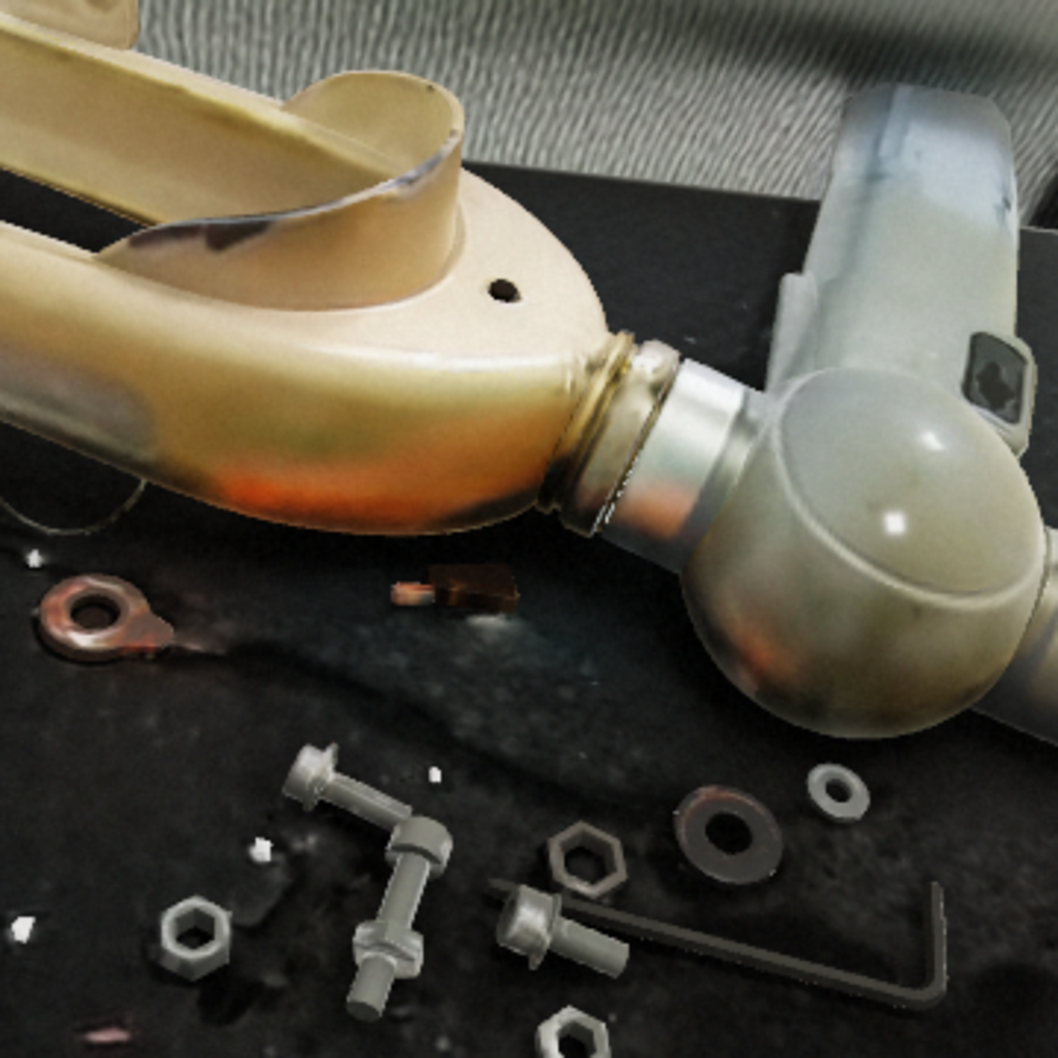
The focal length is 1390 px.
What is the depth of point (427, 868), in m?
0.222
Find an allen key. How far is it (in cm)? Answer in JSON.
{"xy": [933, 962], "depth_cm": 23.2}
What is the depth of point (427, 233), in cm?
25.4
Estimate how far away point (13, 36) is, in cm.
30.5
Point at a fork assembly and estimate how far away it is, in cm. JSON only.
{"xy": [277, 351], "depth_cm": 23.6}
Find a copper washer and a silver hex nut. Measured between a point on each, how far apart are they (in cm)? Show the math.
Copper washer: pixel (89, 645), depth: about 24.4 cm
Silver hex nut: pixel (198, 915), depth: about 21.2 cm
Difference in the image plane: about 4.7 cm
Depth difference = 24.4 - 21.2 = 3.2 cm
Total distance = sqrt(difference in the image plane^2 + depth difference^2) = sqrt(4.7^2 + 3.2^2) = 5.7 cm
